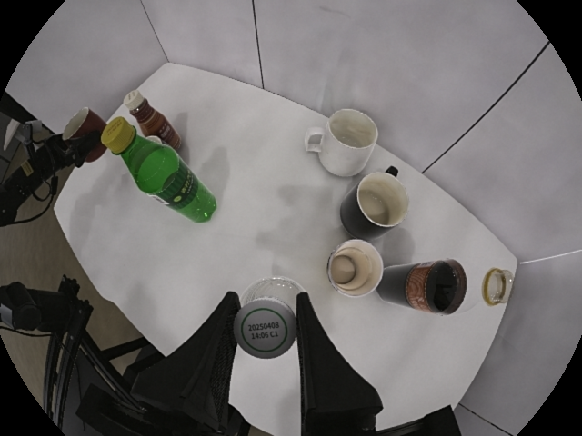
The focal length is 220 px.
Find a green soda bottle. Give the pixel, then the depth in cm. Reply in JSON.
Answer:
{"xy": [149, 177], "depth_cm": 18.7}

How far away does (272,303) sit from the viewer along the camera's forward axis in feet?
0.313

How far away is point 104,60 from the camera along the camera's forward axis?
12.53 inches

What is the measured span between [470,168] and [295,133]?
1.134ft

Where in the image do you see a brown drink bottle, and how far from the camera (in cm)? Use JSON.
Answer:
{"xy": [162, 125], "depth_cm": 32.5}

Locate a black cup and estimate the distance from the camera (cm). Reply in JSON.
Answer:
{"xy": [380, 206], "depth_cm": 36.4}

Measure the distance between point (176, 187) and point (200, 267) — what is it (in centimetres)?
17.0

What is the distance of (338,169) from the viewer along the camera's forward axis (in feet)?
1.176

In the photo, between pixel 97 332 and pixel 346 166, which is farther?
pixel 97 332

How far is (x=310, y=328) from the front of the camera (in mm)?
81

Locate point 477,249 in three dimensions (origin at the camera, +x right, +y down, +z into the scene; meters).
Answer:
(0.410, 0.069, 0.346)

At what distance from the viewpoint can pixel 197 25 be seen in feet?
1.051

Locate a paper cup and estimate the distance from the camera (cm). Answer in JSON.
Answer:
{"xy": [356, 280], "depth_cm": 31.5}

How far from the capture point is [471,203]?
13.64 inches

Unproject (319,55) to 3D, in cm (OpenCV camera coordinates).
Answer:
(4.8, -27.2, 28.9)

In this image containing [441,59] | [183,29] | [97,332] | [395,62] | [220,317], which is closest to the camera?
[220,317]

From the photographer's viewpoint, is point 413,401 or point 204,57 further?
point 204,57

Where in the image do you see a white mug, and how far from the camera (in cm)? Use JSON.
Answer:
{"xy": [357, 138], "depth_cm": 38.2}

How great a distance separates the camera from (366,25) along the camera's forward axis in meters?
0.198

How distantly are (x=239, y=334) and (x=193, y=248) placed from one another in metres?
0.299

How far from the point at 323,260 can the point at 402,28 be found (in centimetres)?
36.7

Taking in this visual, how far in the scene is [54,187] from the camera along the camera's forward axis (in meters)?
0.191

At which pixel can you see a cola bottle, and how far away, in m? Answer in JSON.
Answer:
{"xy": [464, 289], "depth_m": 0.137}
